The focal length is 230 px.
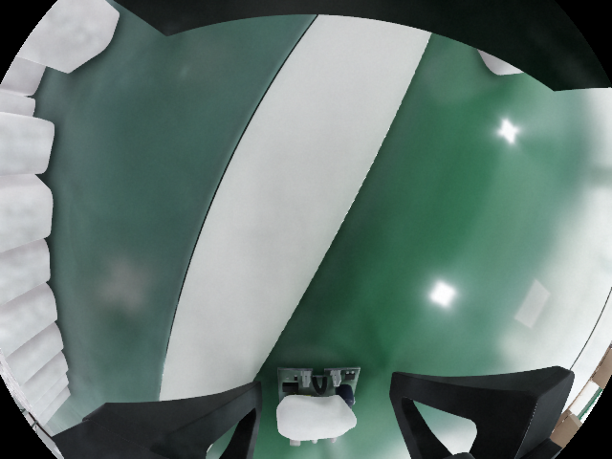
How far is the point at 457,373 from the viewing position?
0.322 ft

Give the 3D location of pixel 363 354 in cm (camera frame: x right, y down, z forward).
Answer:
(2.6, 5.6, 9.2)

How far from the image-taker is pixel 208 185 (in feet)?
0.237

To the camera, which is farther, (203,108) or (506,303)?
(506,303)

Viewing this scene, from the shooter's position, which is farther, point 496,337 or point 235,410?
point 496,337

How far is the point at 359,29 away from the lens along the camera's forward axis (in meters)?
0.062

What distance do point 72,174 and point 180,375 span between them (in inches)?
4.37

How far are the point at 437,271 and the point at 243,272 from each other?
0.076m

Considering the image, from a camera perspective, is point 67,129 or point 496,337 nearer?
point 67,129

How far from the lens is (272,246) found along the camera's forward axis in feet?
0.248

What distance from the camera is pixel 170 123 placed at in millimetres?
68

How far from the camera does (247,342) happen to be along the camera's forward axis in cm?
8.3

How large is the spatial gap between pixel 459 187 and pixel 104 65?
0.168 meters

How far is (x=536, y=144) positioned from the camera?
7.5 centimetres

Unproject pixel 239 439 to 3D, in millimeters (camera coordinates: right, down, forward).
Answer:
(-25, 80, 60)

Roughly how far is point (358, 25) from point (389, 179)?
0.199 ft

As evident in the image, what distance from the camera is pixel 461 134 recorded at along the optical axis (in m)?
0.075
